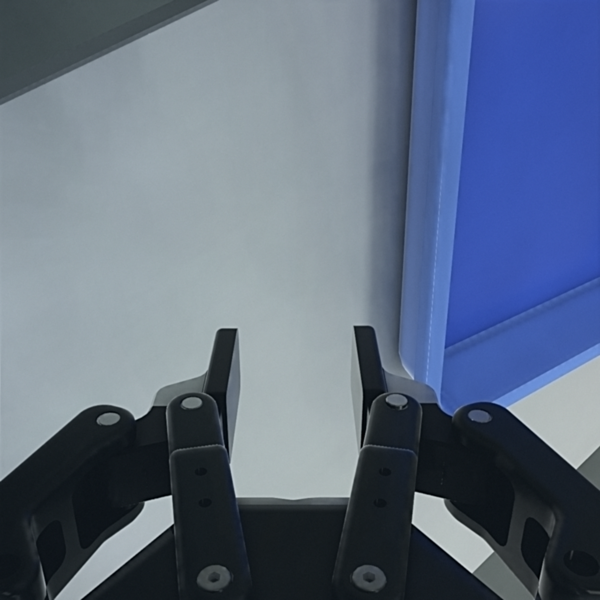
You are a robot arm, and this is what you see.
Along the line the hand is pointing, how far ahead of the fingertips does the spot at 237,240 lie? Round it. Answer: 0.12 meters
To get my fingers lined up with the spot at 28,176, which way and how far do I move sideways? Round it. Answer: Left 0.10 meters
tool tip to the spot at 117,72, distance please
Round it. Answer: 0.13 meters
How far above or below the gripper's pointing line does the spot at 28,176 sit in the in-hand camera? Round it. Answer: Up 0.03 meters
In the direction the gripper is pointing, how far off is the spot at 28,176? Round it. Answer: 0.07 meters
Would you need to slide right to line up with the spot at 237,240? Write 1 for yes and 0 for no. Answer: 0
